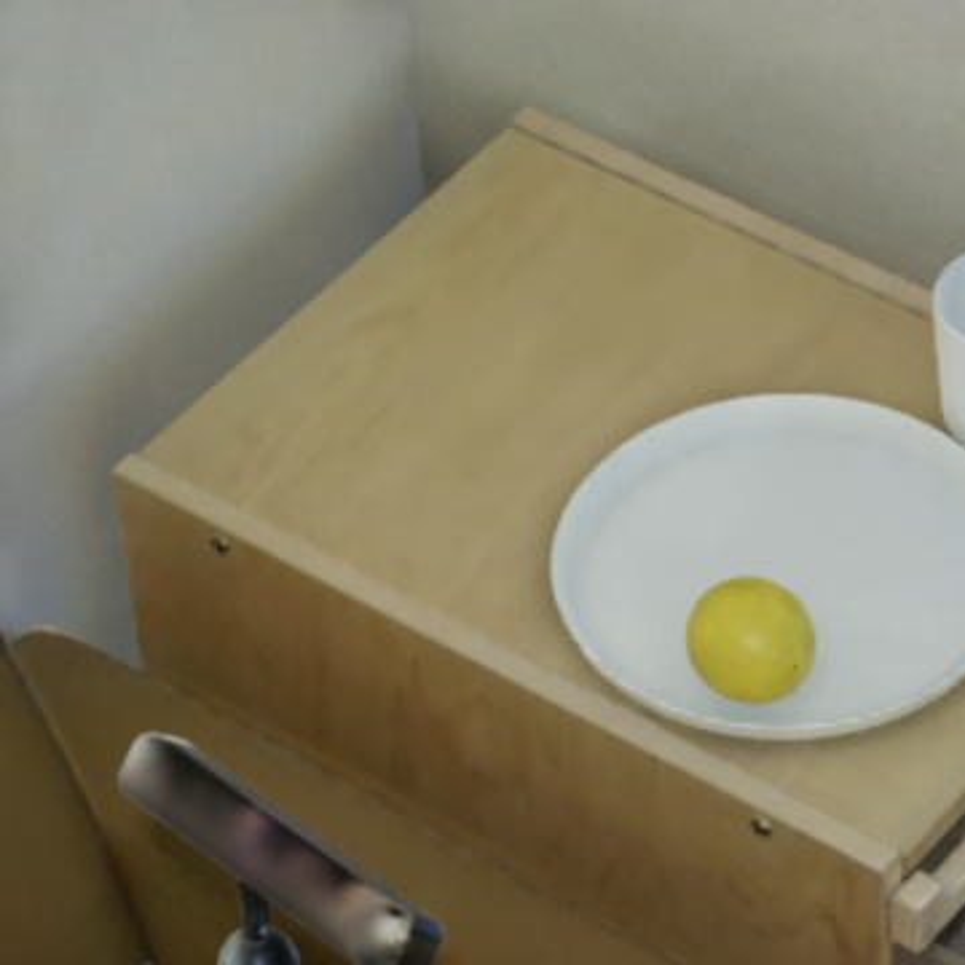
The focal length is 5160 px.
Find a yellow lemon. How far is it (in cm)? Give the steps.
Pixel: (727, 644)
Opposite edges: (686, 640), (817, 640)
Size in the image = 817 - 686 = 131 px
Real size ≈ 7.1 cm
Distance = focal length · real size / size in the image = 5160 · 7.1 / 131 = 279.7 cm
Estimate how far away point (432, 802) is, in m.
2.978
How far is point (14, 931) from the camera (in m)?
2.790
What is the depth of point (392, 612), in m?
2.886
